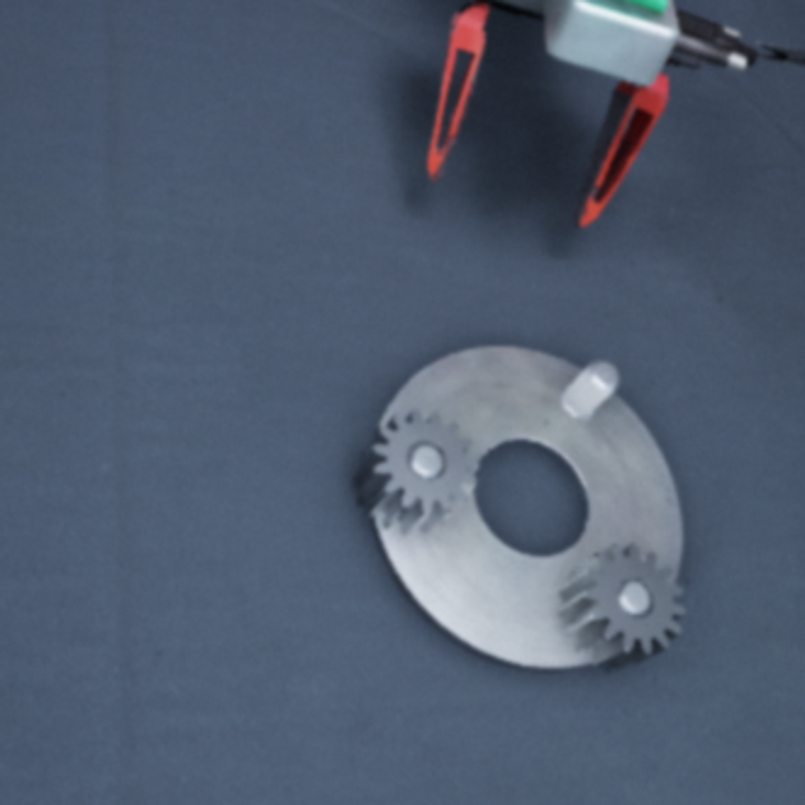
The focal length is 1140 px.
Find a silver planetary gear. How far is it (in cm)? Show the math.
Location: (596, 589)
Edges: (563, 634), (666, 583)
Size in the image = √((666 − 563)² + (634 − 583)²) = 115 px
Physical size ≈ 4.4 cm
Distance from the camera = focal length × physical size / size in the image = 1140 × 4.4 / 115 = 43.6 cm
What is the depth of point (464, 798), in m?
0.405
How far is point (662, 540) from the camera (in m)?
0.473
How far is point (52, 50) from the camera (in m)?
0.504
